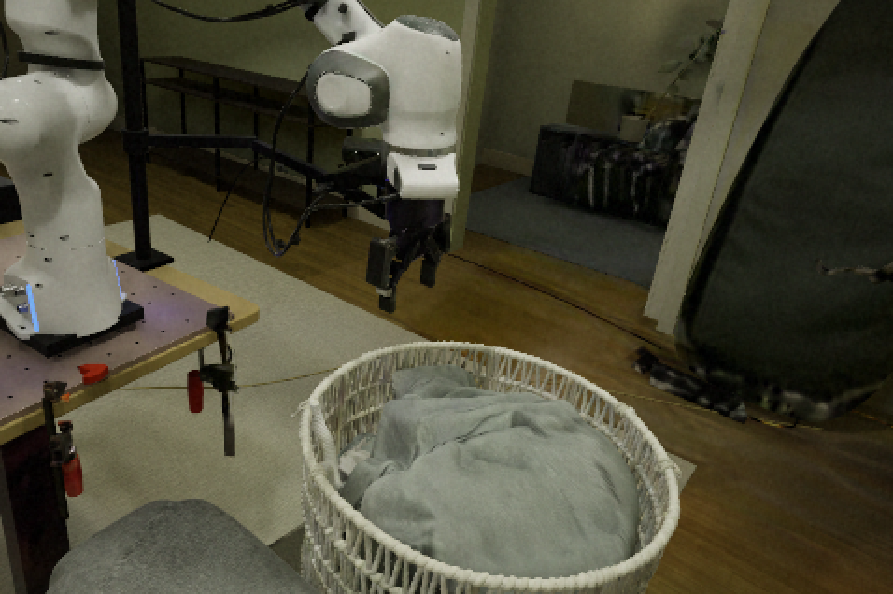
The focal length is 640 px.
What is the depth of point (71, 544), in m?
1.57
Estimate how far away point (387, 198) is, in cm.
74.6
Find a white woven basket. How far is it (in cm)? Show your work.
Position in the image: (658, 471)
Endpoints: (300, 490), (677, 490)
Apparent size = 677 − 300 = 377 px
Physical size ≈ 51.0 cm
Distance = focal length × physical size ÷ apparent size = 640 × 51.0 ÷ 377 = 86.6 cm
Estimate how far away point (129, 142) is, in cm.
124.1
